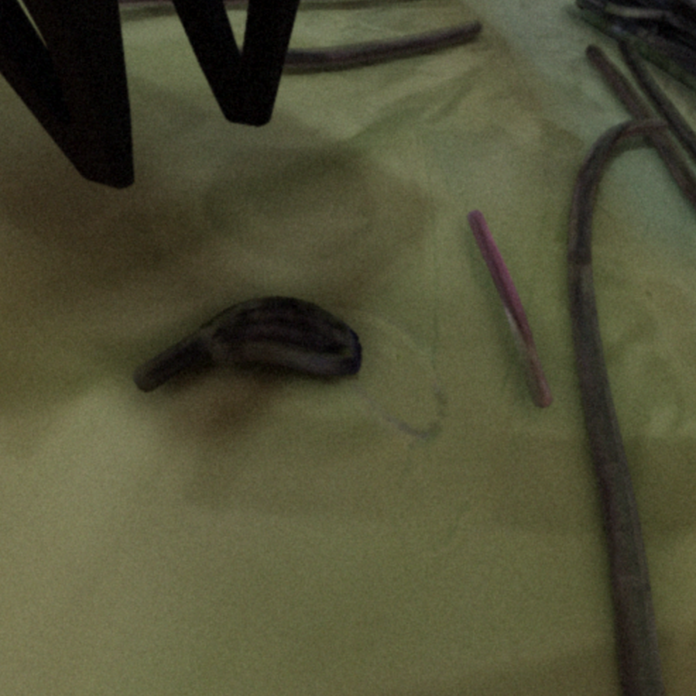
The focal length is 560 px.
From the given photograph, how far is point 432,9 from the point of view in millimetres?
288

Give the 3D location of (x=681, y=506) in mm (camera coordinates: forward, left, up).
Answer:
(159, -91, -40)

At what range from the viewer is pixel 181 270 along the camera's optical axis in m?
0.163

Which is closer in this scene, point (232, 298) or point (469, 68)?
point (232, 298)

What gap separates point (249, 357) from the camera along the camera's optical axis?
14.6 centimetres

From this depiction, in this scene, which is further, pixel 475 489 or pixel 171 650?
pixel 475 489

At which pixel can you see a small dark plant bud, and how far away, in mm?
(321, 340), 150 mm

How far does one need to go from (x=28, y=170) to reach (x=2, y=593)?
11.4 cm

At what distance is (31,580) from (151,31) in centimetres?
20.0

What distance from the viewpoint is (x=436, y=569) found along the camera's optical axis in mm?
138

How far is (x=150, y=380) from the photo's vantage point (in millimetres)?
138

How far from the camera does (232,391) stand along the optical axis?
148 mm

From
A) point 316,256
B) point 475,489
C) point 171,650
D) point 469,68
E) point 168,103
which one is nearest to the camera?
point 171,650

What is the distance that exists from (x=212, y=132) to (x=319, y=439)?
0.388 feet

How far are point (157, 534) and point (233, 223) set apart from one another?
0.291 feet

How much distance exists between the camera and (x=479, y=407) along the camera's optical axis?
161 millimetres

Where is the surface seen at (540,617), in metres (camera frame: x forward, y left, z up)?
(0.138, -0.043, -0.056)

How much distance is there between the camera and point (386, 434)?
0.496 feet
